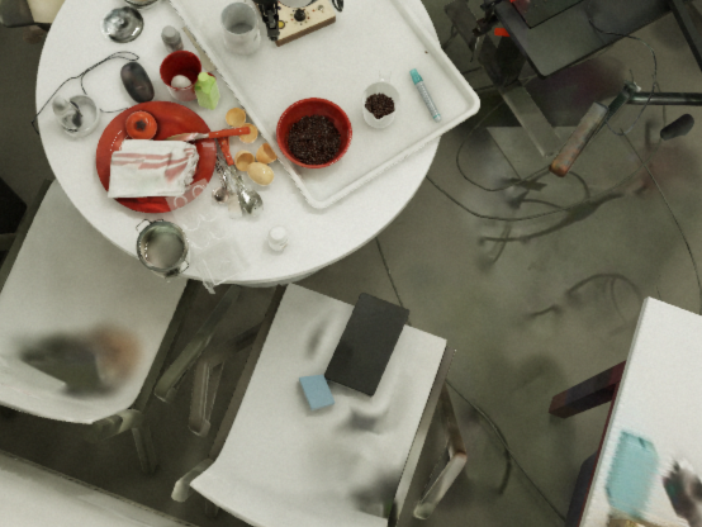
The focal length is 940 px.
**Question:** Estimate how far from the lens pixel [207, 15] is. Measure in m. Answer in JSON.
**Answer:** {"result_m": 2.1}

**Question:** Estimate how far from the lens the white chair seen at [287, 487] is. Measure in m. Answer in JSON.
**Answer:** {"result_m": 2.1}

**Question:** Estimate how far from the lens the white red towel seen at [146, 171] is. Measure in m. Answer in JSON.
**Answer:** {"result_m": 2.0}

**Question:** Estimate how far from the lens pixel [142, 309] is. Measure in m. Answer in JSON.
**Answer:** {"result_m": 2.2}

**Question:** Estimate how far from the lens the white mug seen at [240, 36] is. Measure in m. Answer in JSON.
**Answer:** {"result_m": 2.0}

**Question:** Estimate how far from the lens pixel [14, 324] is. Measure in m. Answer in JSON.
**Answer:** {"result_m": 2.2}

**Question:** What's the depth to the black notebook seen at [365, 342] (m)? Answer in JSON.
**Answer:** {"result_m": 2.2}

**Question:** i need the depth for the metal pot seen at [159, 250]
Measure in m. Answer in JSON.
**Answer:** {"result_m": 1.9}

